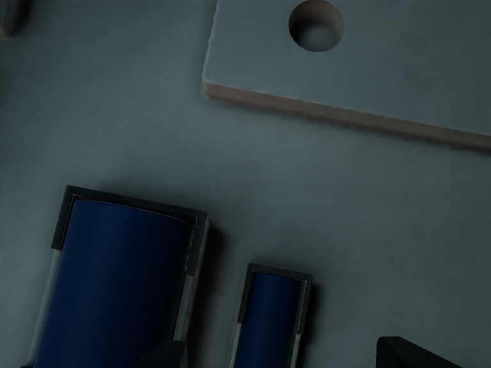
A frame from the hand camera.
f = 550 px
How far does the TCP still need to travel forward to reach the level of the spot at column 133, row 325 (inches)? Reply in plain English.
Only counting the approach direction, the spot at column 133, row 325 is forward of the fingertip plane by 1.1 inches.

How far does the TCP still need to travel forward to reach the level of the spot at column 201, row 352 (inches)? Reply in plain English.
Only counting the approach direction, the spot at column 201, row 352 is forward of the fingertip plane by 2.0 inches.

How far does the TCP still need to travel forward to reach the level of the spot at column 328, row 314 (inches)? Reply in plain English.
Only counting the approach direction, the spot at column 328, row 314 is forward of the fingertip plane by 2.2 inches.

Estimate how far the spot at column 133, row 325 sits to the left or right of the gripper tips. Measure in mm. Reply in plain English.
The horizontal offset in the image from the tool tip to the spot at column 133, row 325 is 34 millimeters to the left.

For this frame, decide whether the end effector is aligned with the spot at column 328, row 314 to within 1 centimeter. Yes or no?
No

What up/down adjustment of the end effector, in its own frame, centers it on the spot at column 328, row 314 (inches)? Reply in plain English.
The up/down offset of the spot at column 328, row 314 from the tool axis, in the gripper's frame, is 0.6 inches down.

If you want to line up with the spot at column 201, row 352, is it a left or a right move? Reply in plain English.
Relative to the end effector, the spot at column 201, row 352 falls on the left.

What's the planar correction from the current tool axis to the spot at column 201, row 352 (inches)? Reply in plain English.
The alignment correction needed for the spot at column 201, row 352 in the gripper's frame is 0.7 inches to the left and 1.0 inches down.

